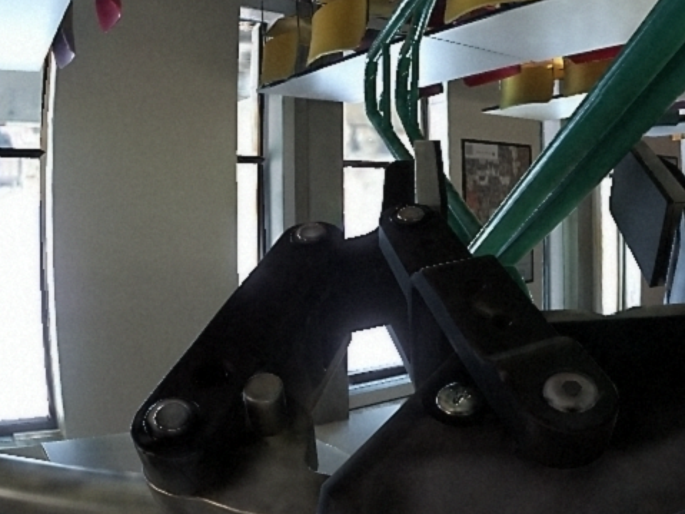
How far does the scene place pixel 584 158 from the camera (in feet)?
0.461

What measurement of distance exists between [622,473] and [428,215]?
0.063 meters

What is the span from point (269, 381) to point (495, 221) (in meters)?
0.108

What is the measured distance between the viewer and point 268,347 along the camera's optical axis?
9.3 centimetres

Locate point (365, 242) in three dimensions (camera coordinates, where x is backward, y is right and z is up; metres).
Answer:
(-0.124, 0.004, 0.003)

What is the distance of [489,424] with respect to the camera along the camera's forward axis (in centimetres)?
7.9

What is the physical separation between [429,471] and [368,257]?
53 mm

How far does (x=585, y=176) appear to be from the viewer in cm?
14.3

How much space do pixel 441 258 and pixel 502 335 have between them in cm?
2.7

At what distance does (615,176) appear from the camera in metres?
0.156

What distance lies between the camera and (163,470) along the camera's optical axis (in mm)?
77

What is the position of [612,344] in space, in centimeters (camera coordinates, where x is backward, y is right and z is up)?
(-8.9, 3.9, -1.3)

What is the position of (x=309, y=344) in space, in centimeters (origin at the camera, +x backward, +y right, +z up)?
(-10.7, -0.5, -1.4)

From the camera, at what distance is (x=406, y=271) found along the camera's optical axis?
106 millimetres

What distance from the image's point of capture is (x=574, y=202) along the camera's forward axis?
0.509 ft

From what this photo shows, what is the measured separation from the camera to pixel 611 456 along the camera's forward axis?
0.072 m

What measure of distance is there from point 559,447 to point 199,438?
0.140 ft
